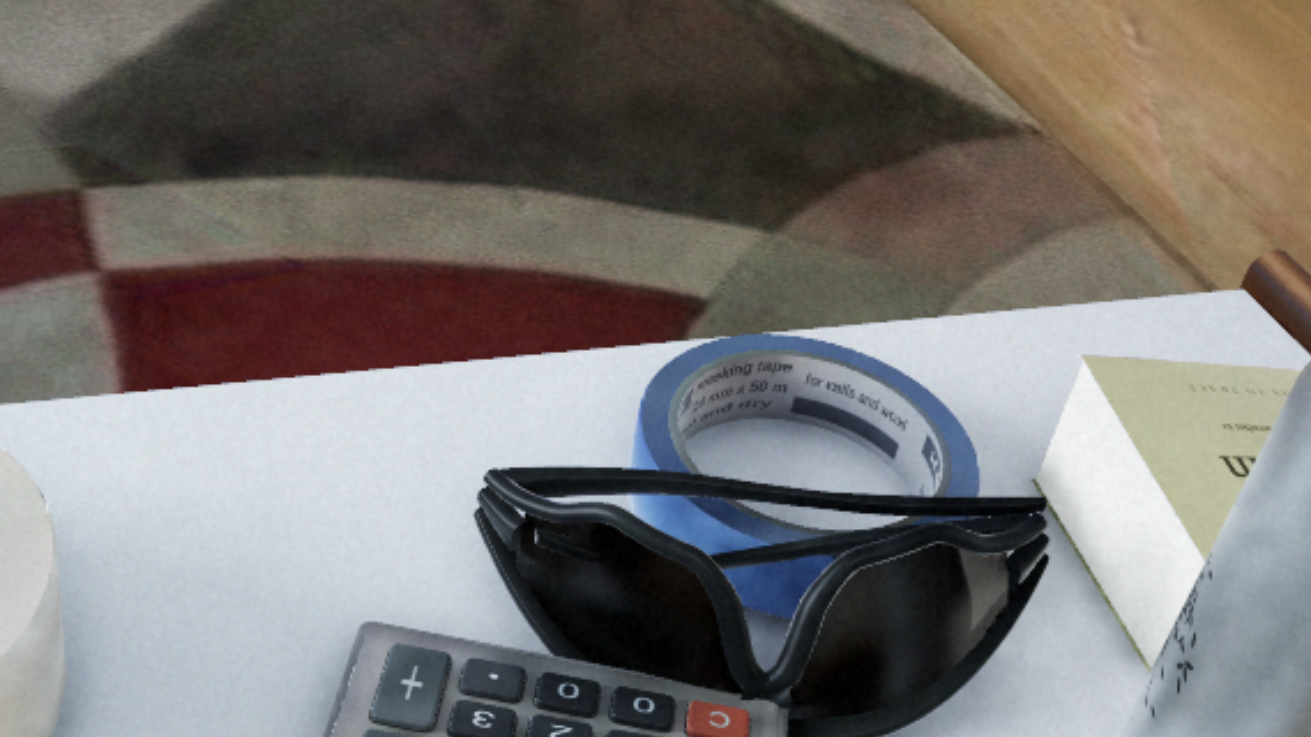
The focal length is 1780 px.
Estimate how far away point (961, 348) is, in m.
0.57
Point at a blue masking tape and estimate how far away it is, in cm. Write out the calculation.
Pixel: (835, 392)
Edge pixels: (643, 395), (960, 425)
Apparent size = sqrt((960 - 643)^2 + (425 - 395)^2) = 318 px
Actual size: about 9.0 cm
Depth = focal length * actual size / apparent size = 1780 * 9.0 / 318 = 50.4 cm
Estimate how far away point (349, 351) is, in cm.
117.0
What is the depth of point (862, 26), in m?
1.65
